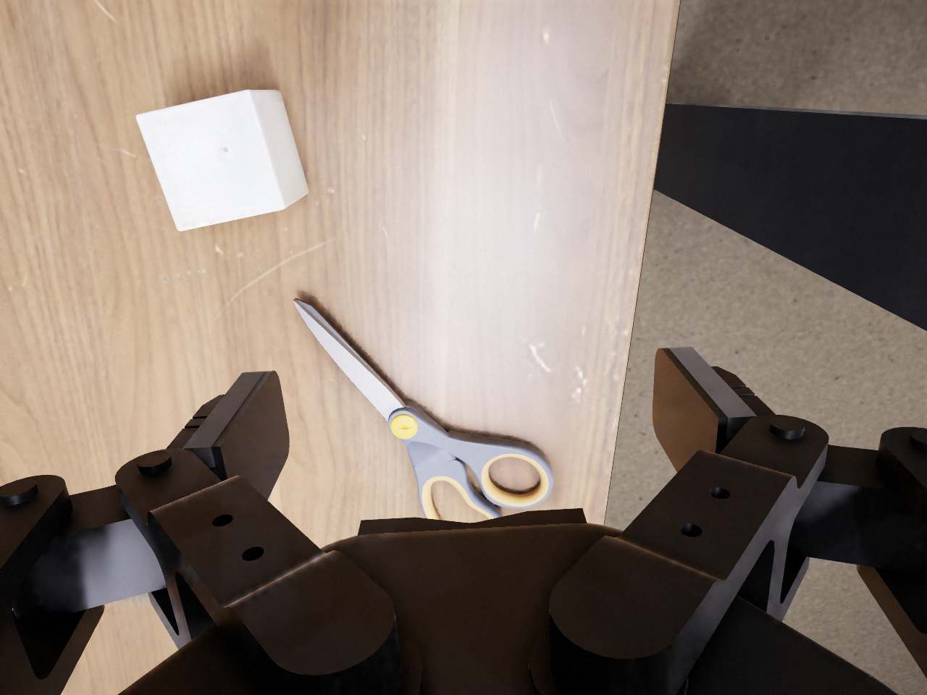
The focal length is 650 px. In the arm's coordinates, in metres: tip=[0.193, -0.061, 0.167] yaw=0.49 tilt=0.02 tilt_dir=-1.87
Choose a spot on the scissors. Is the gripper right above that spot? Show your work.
Scissors: at (447, 457)
Spot straight below the gripper: (466, 218)
Error right in the image ≈ -0.020 m
Error up in the image ≈ -0.144 m
Image right, in the arm's axes = (cos(yaw), sin(yaw)) = (cos(0.49), sin(0.49)) = (0.882, 0.471)
Image up, in the arm's axes = (-sin(yaw), cos(yaw)) = (-0.471, 0.882)
Move = error right * image right + error up * image up = -0.020 * (0.882, 0.471) + (-0.144) * (-0.471, 0.882) = (0.050, -0.136) m
Target = tip + move = (0.193, -0.061) + (0.050, -0.136) = (0.243, -0.197) m
Distance to move = sqrt(0.050^2 + (-0.136)^2) = 0.145 m
Lined up (within 0.02 m)? 0.145 >= 0.02, so no
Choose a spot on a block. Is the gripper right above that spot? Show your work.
Block: at (237, 137)
Spot straight below the gripper: (466, 218)
Error right in the image ≈ -0.101 m
Error up in the image ≈ 0.053 m
Image right, in the arm's axes = (cos(yaw), sin(yaw)) = (cos(0.49), sin(0.49)) = (0.882, 0.471)
Image up, in the arm's axes = (-sin(yaw), cos(yaw)) = (-0.471, 0.882)
Move = error right * image right + error up * image up = -0.101 * (0.882, 0.471) + 0.053 * (-0.471, 0.882) = (-0.114, -0.001) m
Target = tip + move = (0.193, -0.061) + (-0.114, -0.001) = (0.079, -0.062) m
Distance to move = sqrt((-0.114)^2 + (-0.001)^2) = 0.114 m
Lined up (within 0.02 m)? 0.114 >= 0.02, so no
